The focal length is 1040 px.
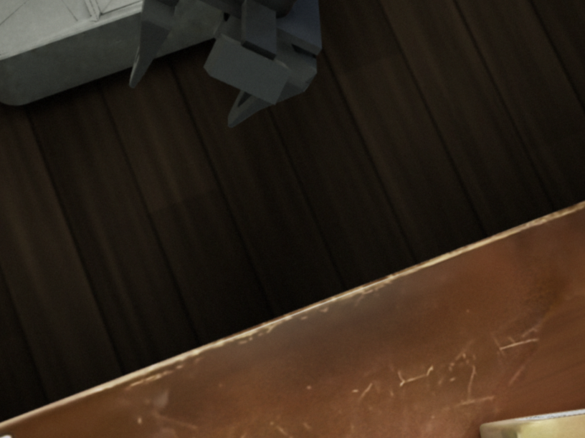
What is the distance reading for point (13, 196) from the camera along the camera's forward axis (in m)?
1.623

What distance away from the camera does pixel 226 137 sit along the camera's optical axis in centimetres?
167.3

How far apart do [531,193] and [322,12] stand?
0.454 m

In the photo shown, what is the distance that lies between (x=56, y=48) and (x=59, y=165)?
0.799 ft

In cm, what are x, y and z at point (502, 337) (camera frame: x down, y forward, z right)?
(9.7, 85.9, 17.1)

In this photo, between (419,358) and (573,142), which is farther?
(573,142)

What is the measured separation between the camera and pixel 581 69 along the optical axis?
1.747 meters

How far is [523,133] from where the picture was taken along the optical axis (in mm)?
1714

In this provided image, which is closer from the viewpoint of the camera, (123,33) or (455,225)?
(123,33)

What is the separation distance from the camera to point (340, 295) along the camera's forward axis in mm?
857

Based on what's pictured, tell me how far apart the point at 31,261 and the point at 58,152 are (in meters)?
0.180

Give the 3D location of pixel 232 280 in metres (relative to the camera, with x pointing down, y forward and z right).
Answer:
(0.097, 1.620, -0.093)

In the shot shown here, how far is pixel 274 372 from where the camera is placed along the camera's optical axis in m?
0.838

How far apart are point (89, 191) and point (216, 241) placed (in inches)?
8.46

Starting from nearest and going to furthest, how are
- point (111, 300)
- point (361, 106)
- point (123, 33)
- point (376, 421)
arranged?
point (376, 421)
point (123, 33)
point (111, 300)
point (361, 106)

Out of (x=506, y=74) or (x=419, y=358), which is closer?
(x=419, y=358)

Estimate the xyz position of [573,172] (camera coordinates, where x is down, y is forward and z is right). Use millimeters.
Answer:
(-75, 1705, 456)

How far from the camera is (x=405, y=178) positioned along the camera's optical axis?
5.513ft

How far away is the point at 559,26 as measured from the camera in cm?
176.2

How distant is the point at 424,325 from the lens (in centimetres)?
85.6

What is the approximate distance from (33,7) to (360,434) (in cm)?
87.3

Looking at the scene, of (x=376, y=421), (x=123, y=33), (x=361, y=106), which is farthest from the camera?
(x=361, y=106)

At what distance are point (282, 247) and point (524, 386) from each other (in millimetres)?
819
